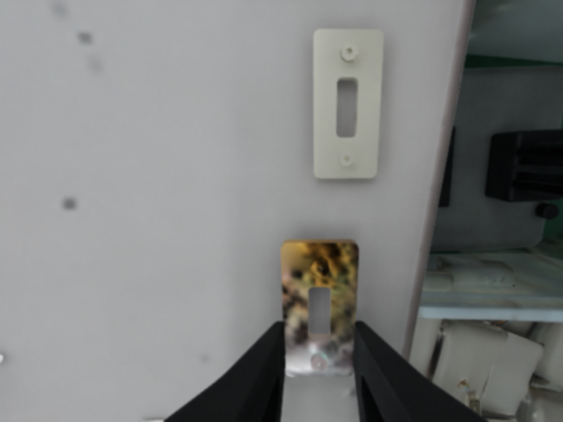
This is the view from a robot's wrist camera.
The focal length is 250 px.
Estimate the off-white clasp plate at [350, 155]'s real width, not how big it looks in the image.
Just about 22 mm.
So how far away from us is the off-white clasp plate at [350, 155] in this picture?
Depth: 85 mm.
